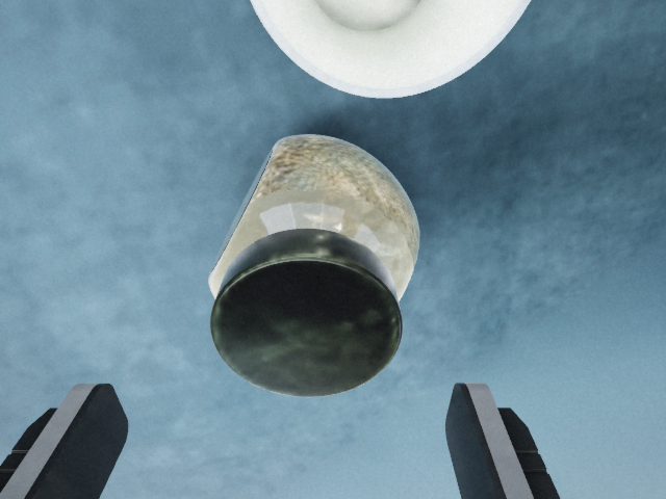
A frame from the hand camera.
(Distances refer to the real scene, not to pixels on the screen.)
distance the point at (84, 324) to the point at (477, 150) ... 26.6 cm
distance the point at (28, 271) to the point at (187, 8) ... 18.3 cm
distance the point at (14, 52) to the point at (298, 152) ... 14.2 cm
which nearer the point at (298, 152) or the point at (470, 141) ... the point at (298, 152)
